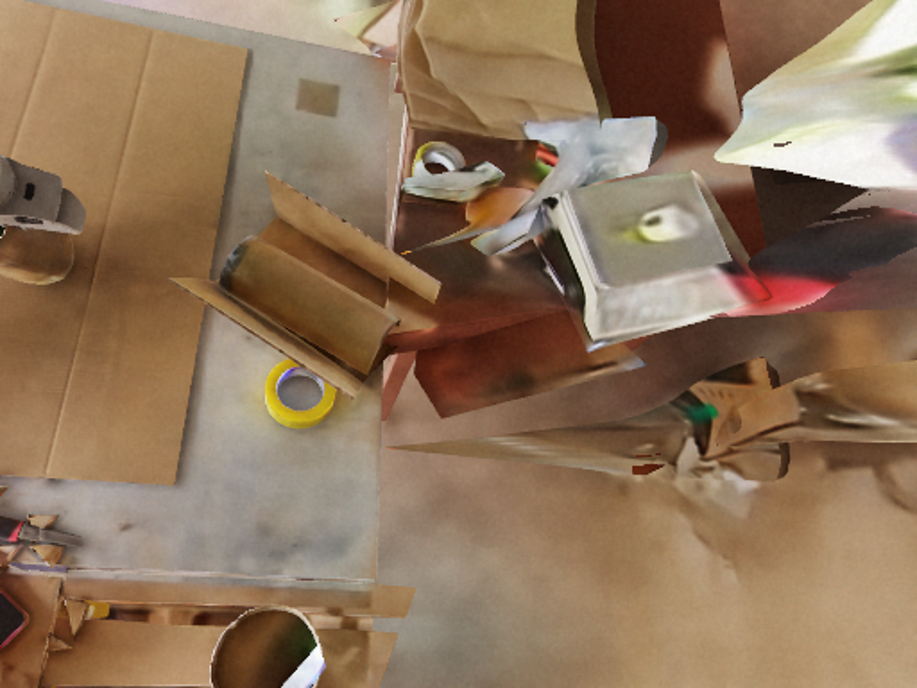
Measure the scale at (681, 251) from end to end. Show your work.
Real span ~ 32.0 cm
Edge pixels: (629, 179), (670, 329)
Apparent span = sqrt((670 - 629)**2 + (329 - 179)**2) = 156 px
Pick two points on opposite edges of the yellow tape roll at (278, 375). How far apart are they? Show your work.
Real span ~ 12.4 cm
Edge pixels: (266, 379), (325, 417)
Apparent span = sqrt((325 - 266)**2 + (417 - 379)**2) = 70 px
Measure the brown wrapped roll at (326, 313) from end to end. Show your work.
Real span ~ 33.4 cm
Edge pixels: (229, 255), (386, 348)
Apparent span = sqrt((386 - 229)**2 + (348 - 255)**2) = 182 px
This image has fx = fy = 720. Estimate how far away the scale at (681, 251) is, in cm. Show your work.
Depth = focal length * real span / apparent span = 720 * 32.0 / 156 = 147.7 cm
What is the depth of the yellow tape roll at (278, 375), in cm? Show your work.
Depth = focal length * real span / apparent span = 720 * 12.4 / 70 = 127.5 cm
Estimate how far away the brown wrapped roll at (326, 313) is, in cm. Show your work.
Depth = focal length * real span / apparent span = 720 * 33.4 / 182 = 132.1 cm
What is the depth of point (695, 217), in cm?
148.2
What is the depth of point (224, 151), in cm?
150.3
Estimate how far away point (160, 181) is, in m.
1.440
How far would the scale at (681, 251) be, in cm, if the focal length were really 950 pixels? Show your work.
Depth = focal length * real span / apparent span = 950 * 32.0 / 156 = 194.9 cm
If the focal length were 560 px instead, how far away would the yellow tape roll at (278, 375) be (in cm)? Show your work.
Depth = focal length * real span / apparent span = 560 * 12.4 / 70 = 99.2 cm
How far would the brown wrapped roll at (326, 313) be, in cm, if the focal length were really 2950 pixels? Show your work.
Depth = focal length * real span / apparent span = 2950 * 33.4 / 182 = 541.4 cm
